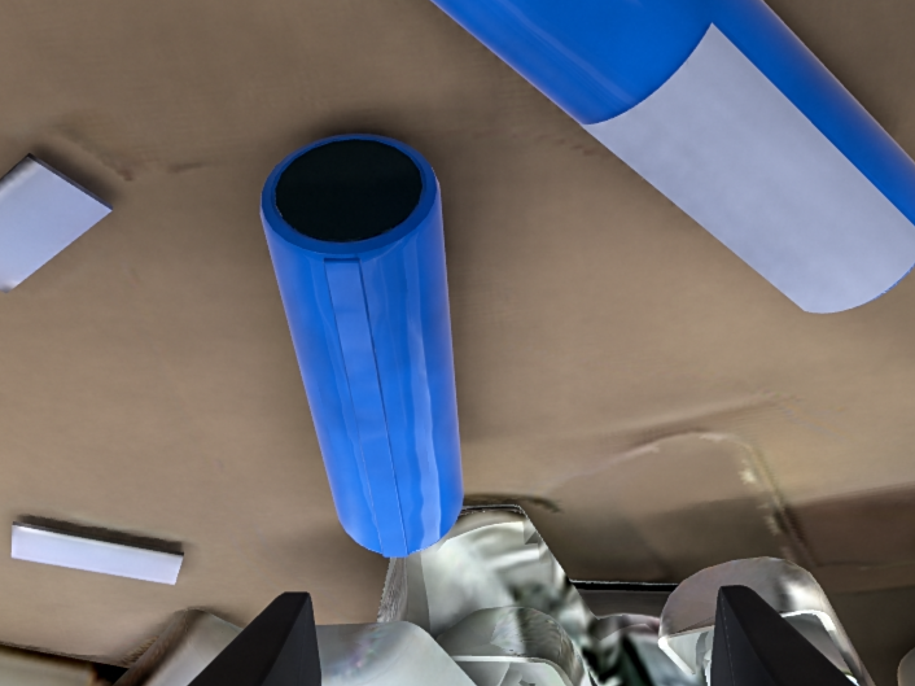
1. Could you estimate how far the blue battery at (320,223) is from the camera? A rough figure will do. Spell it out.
Thirteen centimetres.
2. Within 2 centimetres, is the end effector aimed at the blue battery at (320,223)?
No.
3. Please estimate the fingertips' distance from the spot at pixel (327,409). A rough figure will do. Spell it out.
Five centimetres.
